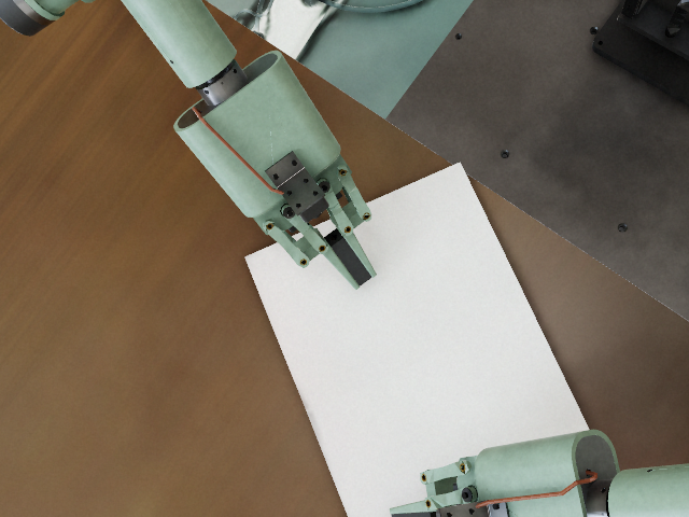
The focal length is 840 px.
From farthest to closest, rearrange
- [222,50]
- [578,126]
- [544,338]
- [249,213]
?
[578,126], [544,338], [249,213], [222,50]

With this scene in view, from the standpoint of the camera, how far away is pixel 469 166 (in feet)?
3.84

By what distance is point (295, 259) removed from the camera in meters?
0.70

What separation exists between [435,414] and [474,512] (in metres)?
0.15

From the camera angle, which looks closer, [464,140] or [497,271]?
[497,271]

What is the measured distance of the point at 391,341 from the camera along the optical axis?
73.6 cm

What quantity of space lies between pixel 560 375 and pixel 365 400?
0.550 ft

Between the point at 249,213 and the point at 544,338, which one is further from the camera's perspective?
the point at 544,338

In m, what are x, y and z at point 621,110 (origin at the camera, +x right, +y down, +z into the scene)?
(0.382, -0.204, 1.154)

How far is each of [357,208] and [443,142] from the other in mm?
518

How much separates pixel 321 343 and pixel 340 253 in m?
0.09

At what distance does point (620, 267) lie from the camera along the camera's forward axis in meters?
1.11

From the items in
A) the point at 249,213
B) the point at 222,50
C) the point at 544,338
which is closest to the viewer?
the point at 222,50

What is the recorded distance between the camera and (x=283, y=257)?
0.77 meters

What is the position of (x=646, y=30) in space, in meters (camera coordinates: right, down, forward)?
(0.402, -0.303, 1.115)

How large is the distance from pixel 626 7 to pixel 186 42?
0.72 m

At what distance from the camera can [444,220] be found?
0.75 metres

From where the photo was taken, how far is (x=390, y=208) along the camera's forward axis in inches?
29.98

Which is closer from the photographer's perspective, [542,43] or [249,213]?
[249,213]

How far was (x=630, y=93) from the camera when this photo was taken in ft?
3.80

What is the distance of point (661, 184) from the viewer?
3.689 feet

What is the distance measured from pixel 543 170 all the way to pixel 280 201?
22.86 inches

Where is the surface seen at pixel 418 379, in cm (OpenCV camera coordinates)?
(6.4, 10.5, 72.7)
